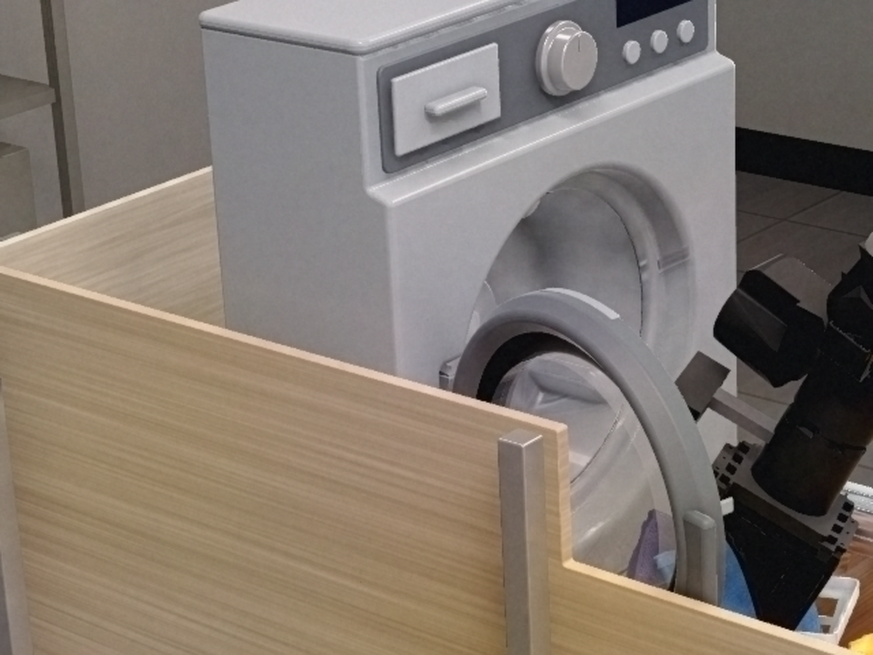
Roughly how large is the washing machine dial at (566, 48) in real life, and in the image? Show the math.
True span ≈ 4.9 cm
Opposite edges: (566, 20), (566, 94)
Span in the image = 94 - 20 = 74 px
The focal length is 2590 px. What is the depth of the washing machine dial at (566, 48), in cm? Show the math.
Depth = focal length · true span / span in the image = 2590 · 4.9 / 74 = 171.5 cm
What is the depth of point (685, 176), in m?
1.82
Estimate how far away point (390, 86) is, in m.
1.58
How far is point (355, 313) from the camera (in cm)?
162.7
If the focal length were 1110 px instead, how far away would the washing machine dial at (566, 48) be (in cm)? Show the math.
Depth = focal length · true span / span in the image = 1110 · 4.9 / 74 = 73.5 cm
